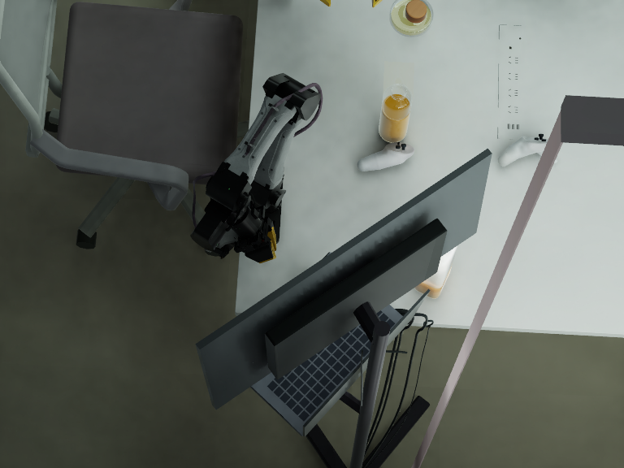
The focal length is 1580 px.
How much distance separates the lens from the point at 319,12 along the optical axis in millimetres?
3724

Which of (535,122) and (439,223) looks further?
(535,122)

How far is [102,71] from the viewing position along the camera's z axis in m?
3.947

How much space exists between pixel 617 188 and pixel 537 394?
793 millimetres

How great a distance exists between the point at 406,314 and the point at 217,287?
126.2 centimetres

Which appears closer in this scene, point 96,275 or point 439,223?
point 439,223

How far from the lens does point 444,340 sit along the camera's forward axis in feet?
13.813

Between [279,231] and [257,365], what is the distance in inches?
26.05

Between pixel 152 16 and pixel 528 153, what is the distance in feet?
3.475

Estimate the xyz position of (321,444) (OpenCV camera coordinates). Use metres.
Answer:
(0.024, 0.543, 4.067)

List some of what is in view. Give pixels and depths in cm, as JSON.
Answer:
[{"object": "white hand controller", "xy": [402, 152], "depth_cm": 354.7}]

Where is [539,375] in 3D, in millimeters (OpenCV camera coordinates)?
(603, 375, 4179)

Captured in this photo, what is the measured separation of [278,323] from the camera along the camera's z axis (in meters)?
2.705

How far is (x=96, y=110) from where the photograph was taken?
390.8cm

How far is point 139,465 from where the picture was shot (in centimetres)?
407.6

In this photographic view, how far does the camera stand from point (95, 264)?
4.271 metres

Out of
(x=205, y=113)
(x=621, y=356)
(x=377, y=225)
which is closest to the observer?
(x=377, y=225)

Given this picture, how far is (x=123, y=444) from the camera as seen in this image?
4095 millimetres
